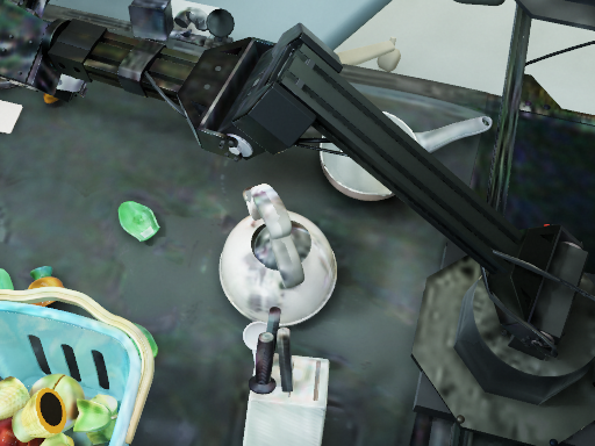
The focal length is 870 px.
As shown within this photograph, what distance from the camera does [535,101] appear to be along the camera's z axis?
1063 mm

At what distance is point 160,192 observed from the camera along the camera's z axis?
0.993 m

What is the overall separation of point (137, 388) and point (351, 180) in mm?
371

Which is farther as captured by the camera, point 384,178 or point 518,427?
point 518,427

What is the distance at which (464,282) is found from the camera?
35.28 inches

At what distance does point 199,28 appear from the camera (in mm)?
1074

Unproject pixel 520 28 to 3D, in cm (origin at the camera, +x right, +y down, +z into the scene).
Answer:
(28.0, -24.5, 109.4)

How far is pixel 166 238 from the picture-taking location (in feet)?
3.168

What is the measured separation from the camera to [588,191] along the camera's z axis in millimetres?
1010

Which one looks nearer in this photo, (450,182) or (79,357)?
(450,182)

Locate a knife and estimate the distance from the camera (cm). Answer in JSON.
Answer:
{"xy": [287, 365], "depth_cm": 74.3}

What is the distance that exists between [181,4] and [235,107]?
1.593 feet

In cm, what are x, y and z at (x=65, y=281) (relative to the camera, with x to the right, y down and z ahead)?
(-25.0, 6.3, 93.9)

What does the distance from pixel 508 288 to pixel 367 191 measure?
302 mm

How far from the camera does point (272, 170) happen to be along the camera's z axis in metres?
1.010

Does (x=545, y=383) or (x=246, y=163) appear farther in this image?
(x=246, y=163)

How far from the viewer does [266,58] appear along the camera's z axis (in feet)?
2.312

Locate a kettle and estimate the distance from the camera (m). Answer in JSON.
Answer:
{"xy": [246, 277], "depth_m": 0.877}

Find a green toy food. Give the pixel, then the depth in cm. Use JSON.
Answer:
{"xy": [93, 418], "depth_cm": 82.5}

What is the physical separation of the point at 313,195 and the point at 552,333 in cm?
35.2

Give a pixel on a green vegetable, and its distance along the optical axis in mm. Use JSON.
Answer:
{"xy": [147, 223], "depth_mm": 965}
